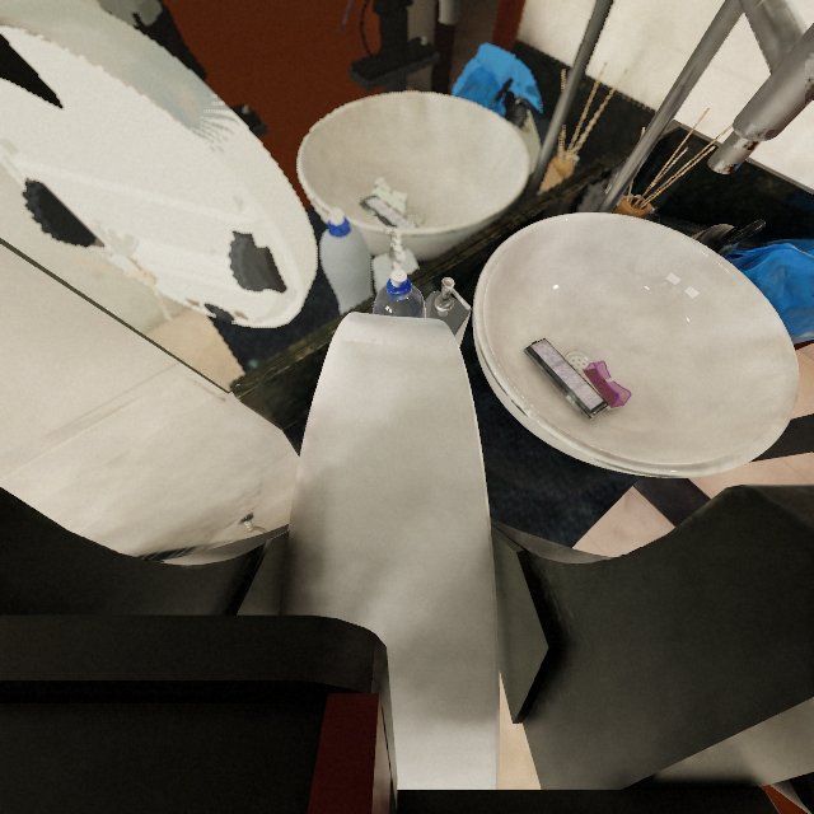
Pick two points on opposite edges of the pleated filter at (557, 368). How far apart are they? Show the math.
True span ≈ 15.0 cm
Opposite edges: (533, 342), (598, 413)
Apparent span = √((598 − 533)² + (413 − 342)²) = 96 px
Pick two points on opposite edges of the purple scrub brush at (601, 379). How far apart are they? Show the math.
True span ≈ 8.2 cm
Opposite edges: (588, 364), (623, 405)
Apparent span = √((623 − 588)² + (405 − 364)²) = 54 px
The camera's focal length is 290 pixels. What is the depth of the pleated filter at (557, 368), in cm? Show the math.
Distance = focal length × true span ÷ apparent span = 290 × 15.0 ÷ 96 = 45.3 cm
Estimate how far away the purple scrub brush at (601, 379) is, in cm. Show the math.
Distance = focal length × true span ÷ apparent span = 290 × 8.2 ÷ 54 = 44.0 cm
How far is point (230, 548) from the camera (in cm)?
7.6
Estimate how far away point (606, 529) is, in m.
1.172
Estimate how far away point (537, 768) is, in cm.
7.3
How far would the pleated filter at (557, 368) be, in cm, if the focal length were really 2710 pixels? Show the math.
Distance = focal length × true span ÷ apparent span = 2710 × 15.0 ÷ 96 = 423.4 cm
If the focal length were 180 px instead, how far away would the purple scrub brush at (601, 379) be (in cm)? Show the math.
Distance = focal length × true span ÷ apparent span = 180 × 8.2 ÷ 54 = 27.3 cm
